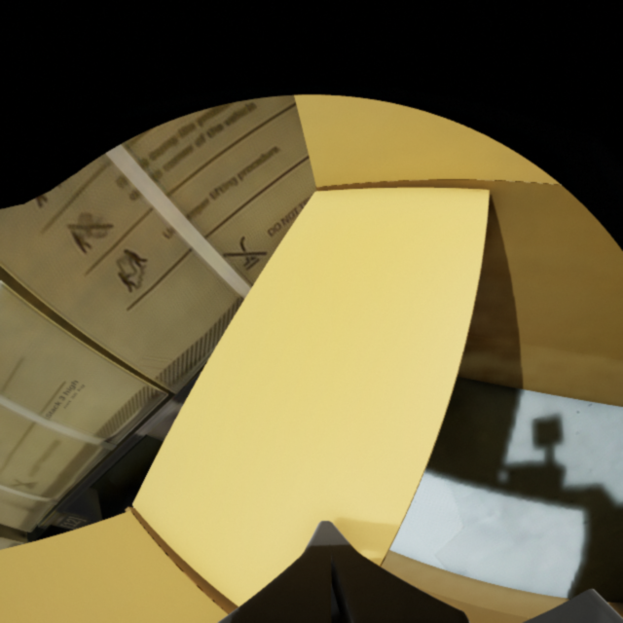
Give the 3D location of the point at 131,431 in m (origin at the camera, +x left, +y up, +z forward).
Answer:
(0.294, -0.197, 0.435)

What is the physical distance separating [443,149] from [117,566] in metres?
0.29

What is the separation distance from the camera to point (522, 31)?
1.2 cm

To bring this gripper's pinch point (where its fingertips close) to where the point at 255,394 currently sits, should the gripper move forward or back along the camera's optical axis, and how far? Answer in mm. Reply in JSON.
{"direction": "forward", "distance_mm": 55}

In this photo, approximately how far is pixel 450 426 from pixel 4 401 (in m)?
0.62

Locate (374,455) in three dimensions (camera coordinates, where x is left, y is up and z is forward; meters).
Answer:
(-0.025, -0.057, 0.114)

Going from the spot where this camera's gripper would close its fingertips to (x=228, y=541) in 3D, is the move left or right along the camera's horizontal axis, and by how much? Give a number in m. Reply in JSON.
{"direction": "left", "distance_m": 0.043}

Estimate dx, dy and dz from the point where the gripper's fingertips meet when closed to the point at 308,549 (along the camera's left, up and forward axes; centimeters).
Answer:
(0.6, 1.8, -2.9)

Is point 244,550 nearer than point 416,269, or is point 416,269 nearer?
point 244,550

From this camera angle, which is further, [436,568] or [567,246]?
[436,568]

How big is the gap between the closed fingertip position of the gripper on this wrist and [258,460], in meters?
0.05

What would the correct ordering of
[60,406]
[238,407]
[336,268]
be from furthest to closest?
[60,406] → [336,268] → [238,407]

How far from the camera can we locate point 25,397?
29.6 cm

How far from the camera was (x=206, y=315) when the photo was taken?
15.90 inches

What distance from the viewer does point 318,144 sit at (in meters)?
0.22

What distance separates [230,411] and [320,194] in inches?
6.83

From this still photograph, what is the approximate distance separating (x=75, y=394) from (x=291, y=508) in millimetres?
398

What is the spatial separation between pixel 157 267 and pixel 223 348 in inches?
8.02

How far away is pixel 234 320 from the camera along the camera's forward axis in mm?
193

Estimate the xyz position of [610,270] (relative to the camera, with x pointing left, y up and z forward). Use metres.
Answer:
(-0.218, 0.030, 0.156)

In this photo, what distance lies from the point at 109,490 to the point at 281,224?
731mm

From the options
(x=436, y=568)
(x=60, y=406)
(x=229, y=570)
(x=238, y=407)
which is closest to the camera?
(x=229, y=570)

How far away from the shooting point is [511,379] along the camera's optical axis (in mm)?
355

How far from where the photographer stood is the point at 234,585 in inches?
3.88

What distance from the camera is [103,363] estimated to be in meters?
0.35

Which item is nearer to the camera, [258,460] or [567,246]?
[258,460]

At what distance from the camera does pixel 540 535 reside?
243 mm
